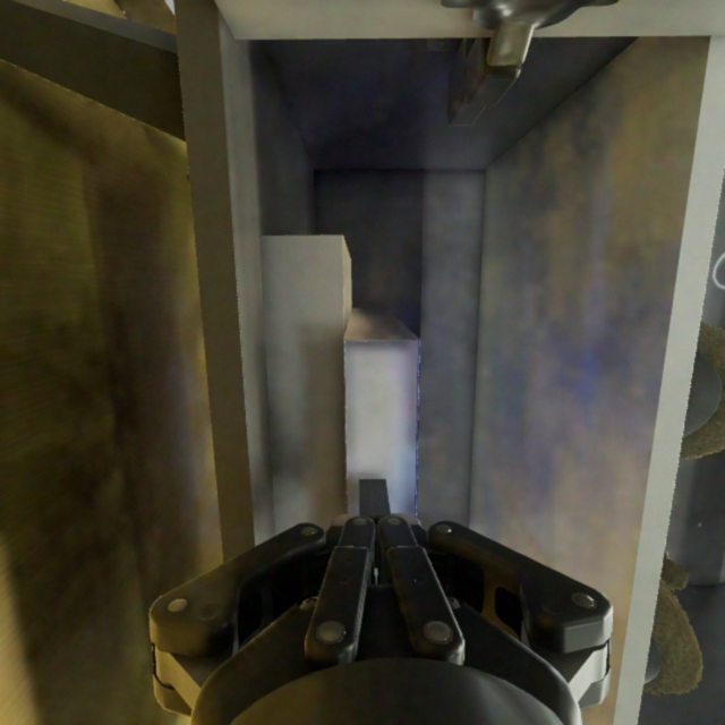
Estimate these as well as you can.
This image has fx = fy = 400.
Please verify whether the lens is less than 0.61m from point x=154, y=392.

Yep

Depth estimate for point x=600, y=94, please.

0.232m

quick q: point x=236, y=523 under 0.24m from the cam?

Yep

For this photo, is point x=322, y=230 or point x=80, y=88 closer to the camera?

Point x=80, y=88

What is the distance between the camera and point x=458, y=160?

0.406m

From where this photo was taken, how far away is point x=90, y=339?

0.263m

